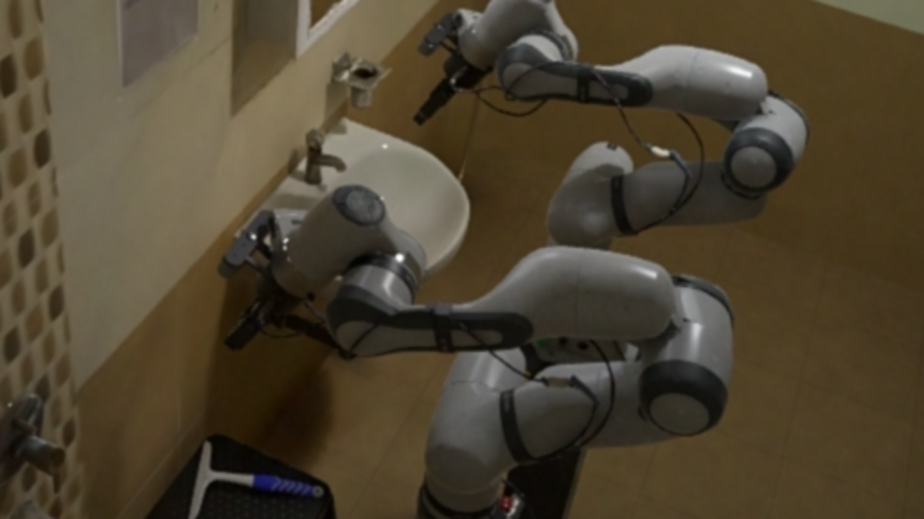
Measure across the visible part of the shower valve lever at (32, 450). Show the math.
Real span ≈ 8.5 cm
Edge pixels: (15, 438), (59, 471)
Span in pixels = √((59 − 15)² + (471 − 438)²) = 55 px
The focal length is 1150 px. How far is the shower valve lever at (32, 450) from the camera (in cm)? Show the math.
Depth = focal length × real span ÷ span in pixels = 1150 × 8.5 ÷ 55 = 177.7 cm
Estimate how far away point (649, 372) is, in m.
1.38
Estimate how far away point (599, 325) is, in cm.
139.3
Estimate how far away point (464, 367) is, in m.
1.63
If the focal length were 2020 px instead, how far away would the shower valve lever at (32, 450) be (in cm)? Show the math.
Depth = focal length × real span ÷ span in pixels = 2020 × 8.5 ÷ 55 = 312.2 cm
